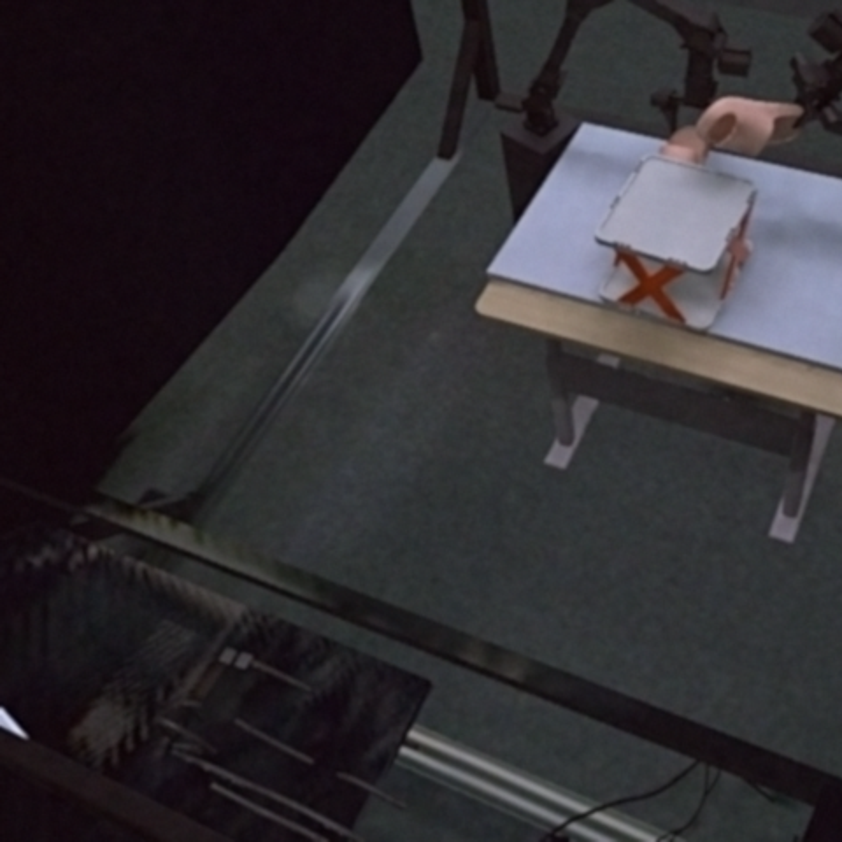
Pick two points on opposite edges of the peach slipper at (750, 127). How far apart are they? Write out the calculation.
Physical span ≈ 10.0 cm
Endpoints: (747, 155), (753, 101)
Span in the image = sqrt((753 - 747)^2 + (155 - 101)^2) = 54 px
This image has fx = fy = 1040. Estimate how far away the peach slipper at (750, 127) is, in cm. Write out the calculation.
Distance from the camera = focal length * physical span / span in the image = 1040 * 10.0 / 54 = 192.6 cm
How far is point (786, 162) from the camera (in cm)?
317.7
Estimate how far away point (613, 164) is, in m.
2.340
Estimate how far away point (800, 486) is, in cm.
234.9
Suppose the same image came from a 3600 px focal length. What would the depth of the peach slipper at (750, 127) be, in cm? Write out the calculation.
Distance from the camera = focal length * physical span / span in the image = 3600 * 10.0 / 54 = 666.7 cm
